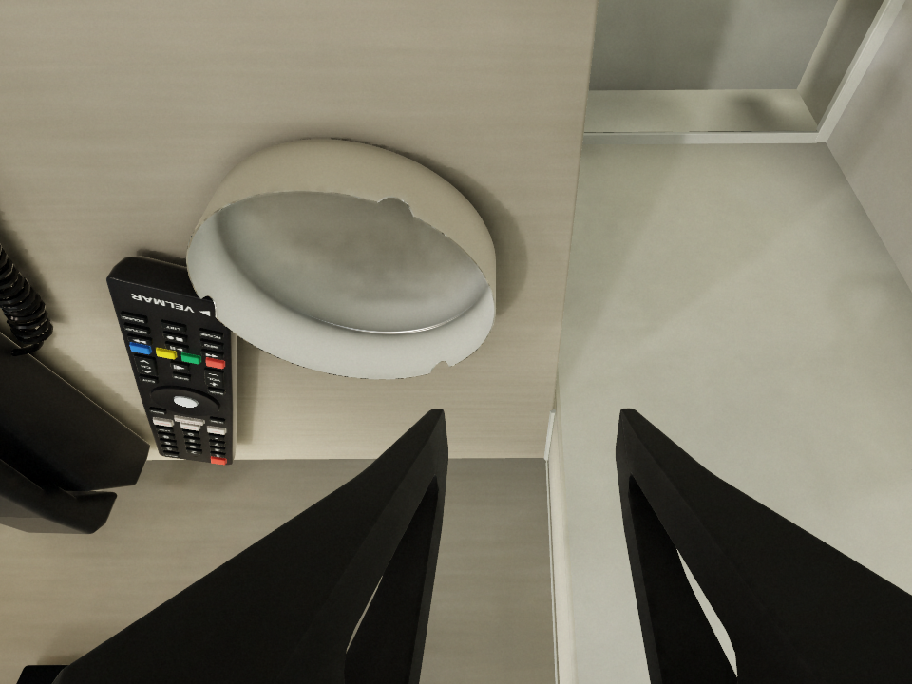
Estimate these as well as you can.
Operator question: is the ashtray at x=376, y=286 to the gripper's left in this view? Yep
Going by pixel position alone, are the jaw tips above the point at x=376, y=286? Nope.
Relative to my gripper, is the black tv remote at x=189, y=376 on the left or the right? The answer is left.
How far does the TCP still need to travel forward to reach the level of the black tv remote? I'd say 12cm.
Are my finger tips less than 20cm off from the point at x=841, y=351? Nope
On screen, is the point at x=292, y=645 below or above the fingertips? In the photo, the point at x=292, y=645 is below the fingertips.
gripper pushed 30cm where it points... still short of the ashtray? Nope
